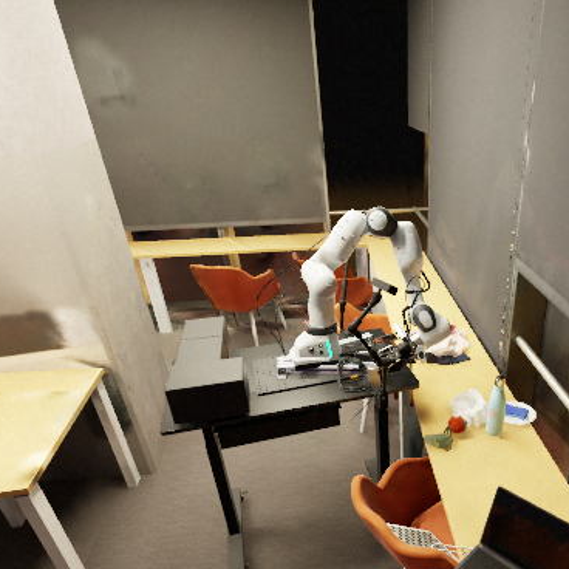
Distance of the laptop at pixel (523, 555) from camera < 2.7m?
yes
Estimate the true distance between the point at (115, 560) and the laptop at pixel (523, 555). Round it.
roughly 2.0m
What is the distance between the camera and the point at (115, 560)? Round it.
It's about 2.4m away.
